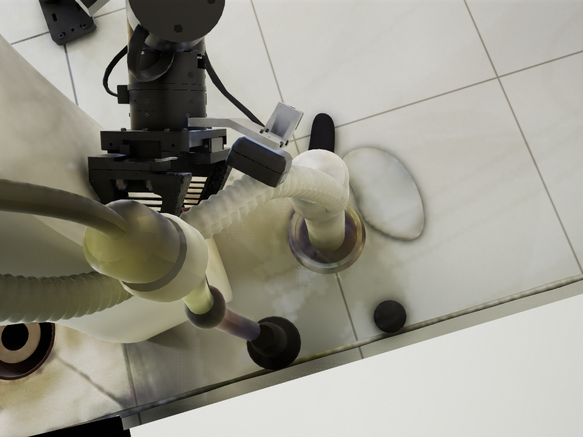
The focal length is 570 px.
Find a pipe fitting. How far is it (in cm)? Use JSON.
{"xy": [150, 239], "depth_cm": 28.4}
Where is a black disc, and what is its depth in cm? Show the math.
Position in the image: (391, 311)
Edges: (378, 304), (401, 328)
Apparent size = √((401 − 378)² + (328 − 304)²) = 33 px
Physical size ≈ 4.0 cm
Depth = focal length × physical size / apparent size = 570 × 4.0 / 33 = 69.1 cm
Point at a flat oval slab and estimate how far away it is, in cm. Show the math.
Position in the image: (384, 205)
Edges: (368, 147), (404, 239)
Apparent size = √((404 − 368)² + (239 − 147)²) = 99 px
Physical size ≈ 13.8 cm
Depth = focal length × physical size / apparent size = 570 × 13.8 / 99 = 79.5 cm
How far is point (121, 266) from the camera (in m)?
0.282
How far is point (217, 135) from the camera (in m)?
0.449
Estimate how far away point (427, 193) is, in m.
0.769
